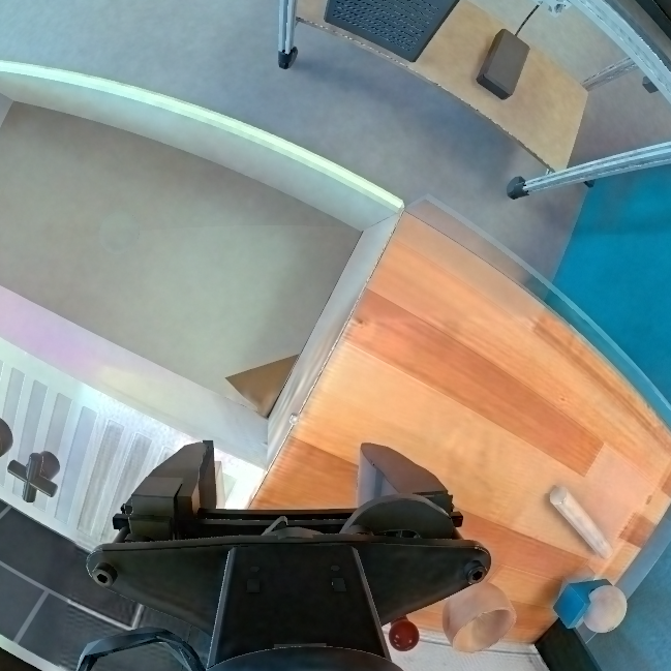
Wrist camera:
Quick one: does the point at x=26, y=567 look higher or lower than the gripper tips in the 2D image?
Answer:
The point at x=26, y=567 is lower in the 2D image.
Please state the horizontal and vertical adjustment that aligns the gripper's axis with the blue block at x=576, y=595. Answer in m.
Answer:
Go 0.241m to the right and 0.150m down.
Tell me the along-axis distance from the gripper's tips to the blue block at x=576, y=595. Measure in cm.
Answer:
5.4cm more.
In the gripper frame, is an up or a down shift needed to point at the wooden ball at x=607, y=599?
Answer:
You'd move down.
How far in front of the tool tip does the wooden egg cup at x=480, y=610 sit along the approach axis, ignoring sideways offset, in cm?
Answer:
It's 2.5cm.
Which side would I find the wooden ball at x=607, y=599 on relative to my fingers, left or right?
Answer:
Right, no doubt.
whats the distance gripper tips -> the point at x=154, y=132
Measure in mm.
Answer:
About 246mm from the point at x=154, y=132.
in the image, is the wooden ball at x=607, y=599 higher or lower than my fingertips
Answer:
The wooden ball at x=607, y=599 is lower in the image.
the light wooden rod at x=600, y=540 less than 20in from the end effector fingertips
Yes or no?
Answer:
yes
